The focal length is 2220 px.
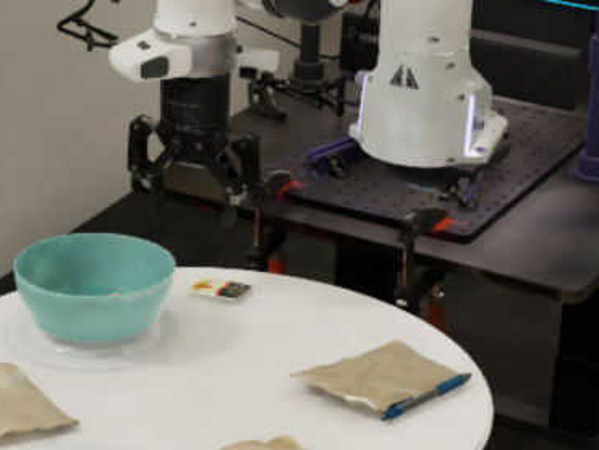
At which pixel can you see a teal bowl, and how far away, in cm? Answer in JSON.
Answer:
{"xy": [46, 277], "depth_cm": 240.6}

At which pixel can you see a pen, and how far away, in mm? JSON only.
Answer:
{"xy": [413, 403], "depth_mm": 2233}

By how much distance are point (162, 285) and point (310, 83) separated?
83.8 centimetres

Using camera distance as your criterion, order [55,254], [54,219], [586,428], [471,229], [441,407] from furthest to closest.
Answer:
1. [54,219]
2. [586,428]
3. [471,229]
4. [55,254]
5. [441,407]

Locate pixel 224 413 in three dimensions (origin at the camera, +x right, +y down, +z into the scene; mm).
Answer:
(-75, 189, 2216)

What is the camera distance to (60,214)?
13.678 feet

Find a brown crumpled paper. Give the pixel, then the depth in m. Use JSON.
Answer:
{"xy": [361, 382], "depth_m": 2.282}

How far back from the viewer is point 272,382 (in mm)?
2284

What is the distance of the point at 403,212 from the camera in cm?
266.2

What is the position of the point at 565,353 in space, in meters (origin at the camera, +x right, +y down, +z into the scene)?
(0.428, 0.207, 3.569)

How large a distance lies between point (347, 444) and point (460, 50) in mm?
688

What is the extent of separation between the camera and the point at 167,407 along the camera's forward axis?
87.57 inches

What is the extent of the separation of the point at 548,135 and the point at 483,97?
180 mm

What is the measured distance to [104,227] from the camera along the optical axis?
4.33 m

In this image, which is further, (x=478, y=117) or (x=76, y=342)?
(x=478, y=117)

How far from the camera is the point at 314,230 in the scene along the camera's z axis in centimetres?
265.0

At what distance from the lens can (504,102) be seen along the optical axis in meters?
3.03

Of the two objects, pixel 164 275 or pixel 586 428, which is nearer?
pixel 164 275

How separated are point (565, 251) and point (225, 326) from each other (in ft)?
1.48

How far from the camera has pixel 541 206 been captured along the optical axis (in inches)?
107.78
